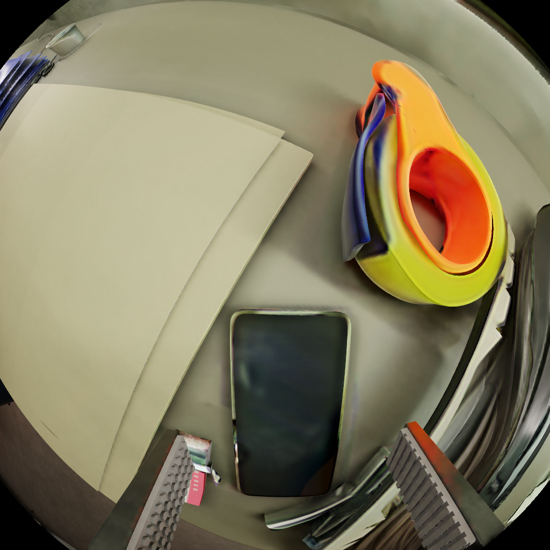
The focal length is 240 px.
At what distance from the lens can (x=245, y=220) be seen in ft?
0.49

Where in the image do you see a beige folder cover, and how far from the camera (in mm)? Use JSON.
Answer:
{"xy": [80, 246], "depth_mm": 147}

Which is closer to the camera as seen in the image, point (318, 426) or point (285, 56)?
point (318, 426)

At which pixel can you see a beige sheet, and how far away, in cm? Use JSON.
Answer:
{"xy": [189, 311], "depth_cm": 14.5}

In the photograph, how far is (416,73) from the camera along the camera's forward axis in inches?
4.10

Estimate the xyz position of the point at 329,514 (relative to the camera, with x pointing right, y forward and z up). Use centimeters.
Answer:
(4.9, 12.9, -21.4)

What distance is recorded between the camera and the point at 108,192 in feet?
0.49

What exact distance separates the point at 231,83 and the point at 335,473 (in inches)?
14.28

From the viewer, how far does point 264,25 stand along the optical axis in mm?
182

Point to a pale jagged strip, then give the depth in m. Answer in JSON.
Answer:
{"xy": [490, 336], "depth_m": 0.110}

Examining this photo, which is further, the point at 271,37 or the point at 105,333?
the point at 271,37

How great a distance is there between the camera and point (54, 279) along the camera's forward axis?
14.5cm

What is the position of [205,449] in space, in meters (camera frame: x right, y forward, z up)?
(-0.050, 0.133, -0.126)

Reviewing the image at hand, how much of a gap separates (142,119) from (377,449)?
351 mm

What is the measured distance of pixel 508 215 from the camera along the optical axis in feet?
0.53

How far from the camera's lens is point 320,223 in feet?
0.53

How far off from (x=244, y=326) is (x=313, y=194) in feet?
0.34

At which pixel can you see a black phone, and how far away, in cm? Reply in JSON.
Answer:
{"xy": [277, 395], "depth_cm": 13.9}

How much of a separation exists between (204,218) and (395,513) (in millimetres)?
304

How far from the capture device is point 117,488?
131 millimetres

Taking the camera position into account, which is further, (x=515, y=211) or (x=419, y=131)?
(x=515, y=211)
